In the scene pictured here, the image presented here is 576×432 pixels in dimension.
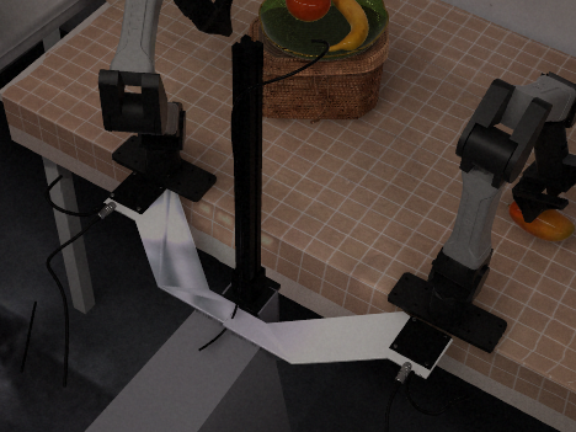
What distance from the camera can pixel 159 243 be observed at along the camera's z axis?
1846 millimetres

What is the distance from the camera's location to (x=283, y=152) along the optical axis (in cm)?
199.2

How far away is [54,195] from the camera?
2316 millimetres

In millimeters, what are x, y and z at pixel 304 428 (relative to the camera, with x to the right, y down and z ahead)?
(39, 502, 2445)

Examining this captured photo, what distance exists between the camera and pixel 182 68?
2.14 meters

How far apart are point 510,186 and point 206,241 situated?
23.09 inches

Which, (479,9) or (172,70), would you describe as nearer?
(172,70)

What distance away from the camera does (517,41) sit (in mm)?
2235

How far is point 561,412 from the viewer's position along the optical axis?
171.9 centimetres

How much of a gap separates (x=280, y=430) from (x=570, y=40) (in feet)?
3.44

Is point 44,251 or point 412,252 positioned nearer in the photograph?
point 412,252

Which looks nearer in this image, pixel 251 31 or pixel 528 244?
pixel 528 244

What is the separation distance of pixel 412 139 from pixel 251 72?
2.327ft

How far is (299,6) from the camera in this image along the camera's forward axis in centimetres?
196.0

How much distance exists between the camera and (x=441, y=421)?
2.47 metres

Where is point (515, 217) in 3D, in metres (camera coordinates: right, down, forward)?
(0.410, 0.002, 1.853)

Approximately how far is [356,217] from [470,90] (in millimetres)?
433

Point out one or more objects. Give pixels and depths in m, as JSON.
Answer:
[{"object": "yellow banana", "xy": [361, 31], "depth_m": 1.927}]
